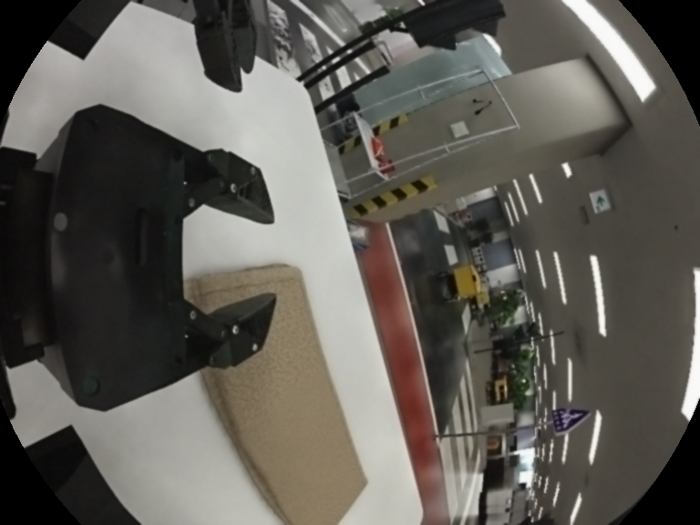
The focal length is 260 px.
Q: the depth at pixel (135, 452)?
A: 11.6 cm.
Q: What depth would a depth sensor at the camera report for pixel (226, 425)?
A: 19.5 cm.
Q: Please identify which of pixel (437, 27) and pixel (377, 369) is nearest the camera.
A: Pixel (377, 369).
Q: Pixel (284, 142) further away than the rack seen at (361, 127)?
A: No.
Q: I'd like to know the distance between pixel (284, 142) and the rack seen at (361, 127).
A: 165.9 cm.
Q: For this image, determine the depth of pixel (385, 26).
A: 118.2 cm.
